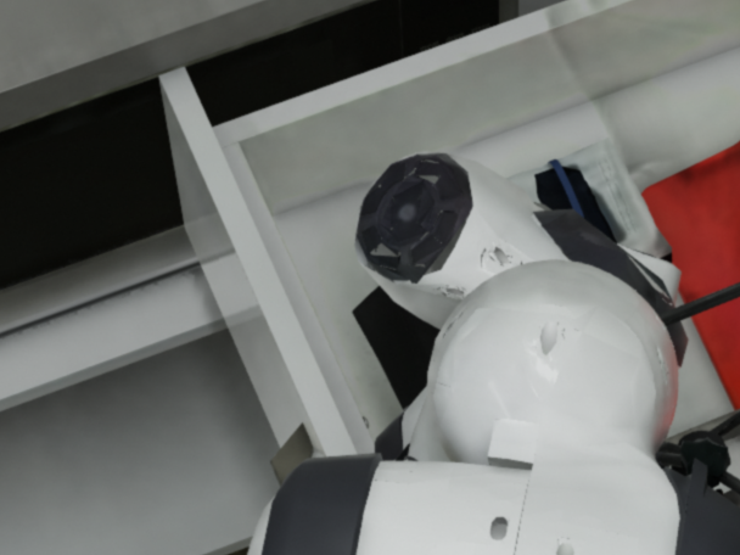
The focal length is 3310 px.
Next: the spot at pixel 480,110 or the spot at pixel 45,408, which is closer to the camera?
spot at pixel 480,110
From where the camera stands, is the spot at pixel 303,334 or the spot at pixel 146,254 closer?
spot at pixel 303,334
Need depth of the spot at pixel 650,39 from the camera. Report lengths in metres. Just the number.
2.18
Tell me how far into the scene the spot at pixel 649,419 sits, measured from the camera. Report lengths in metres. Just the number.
1.38
